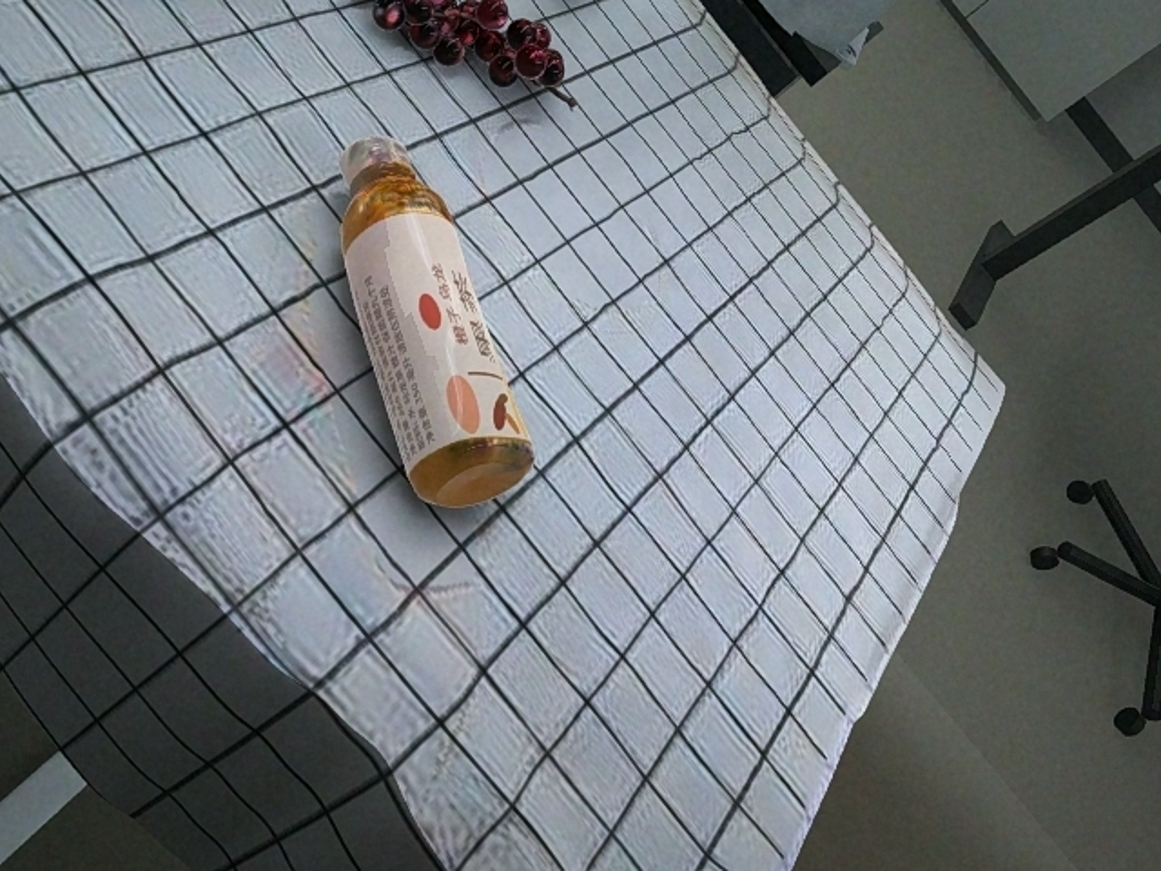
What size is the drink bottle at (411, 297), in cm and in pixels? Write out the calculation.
Physical size ~ 17.6 cm
Edge pixels: (365, 167), (484, 500)
Apparent size = sqrt((484 - 365)**2 + (500 - 167)**2) = 354 px
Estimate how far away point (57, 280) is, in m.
0.477
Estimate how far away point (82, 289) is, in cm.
48.2
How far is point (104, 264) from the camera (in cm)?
49.6
